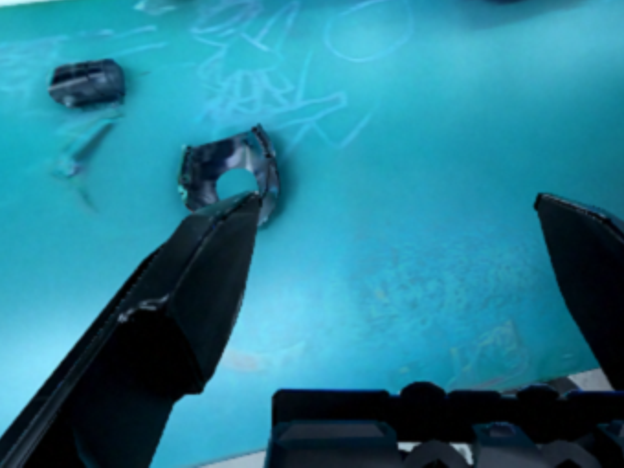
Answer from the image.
width of the black motor barrel in scene = 0.027 m
the black motor barrel depth = 0.210 m
